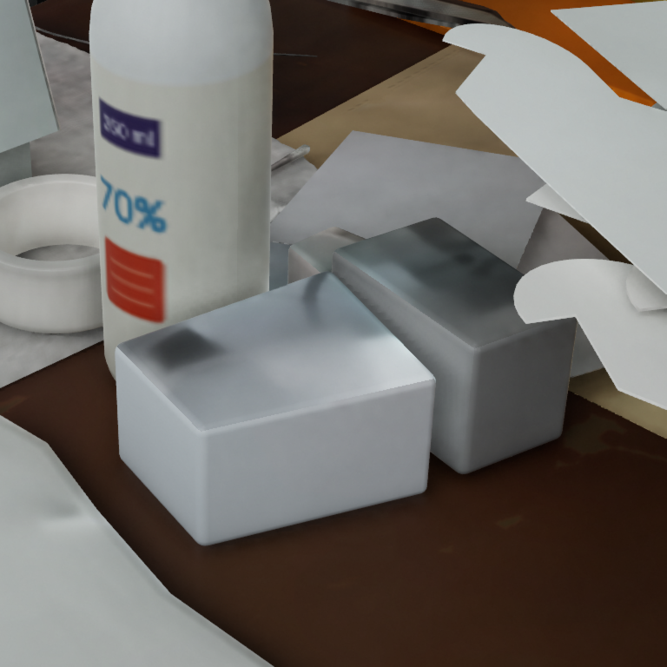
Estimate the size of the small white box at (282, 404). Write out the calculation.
True span ≈ 9.7 cm
Edges: (119, 444), (427, 369)
Apparent span = √((427 − 119)² + (444 − 369)²) = 317 px
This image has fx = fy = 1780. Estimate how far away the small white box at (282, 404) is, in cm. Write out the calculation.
Distance from the camera = focal length × true span ÷ apparent span = 1780 × 9.7 ÷ 317 = 54.5 cm
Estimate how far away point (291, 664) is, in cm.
47.8
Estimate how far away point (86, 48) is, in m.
0.782
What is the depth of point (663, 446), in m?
0.554
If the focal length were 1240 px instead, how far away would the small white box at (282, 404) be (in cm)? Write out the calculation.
Distance from the camera = focal length × true span ÷ apparent span = 1240 × 9.7 ÷ 317 = 37.9 cm
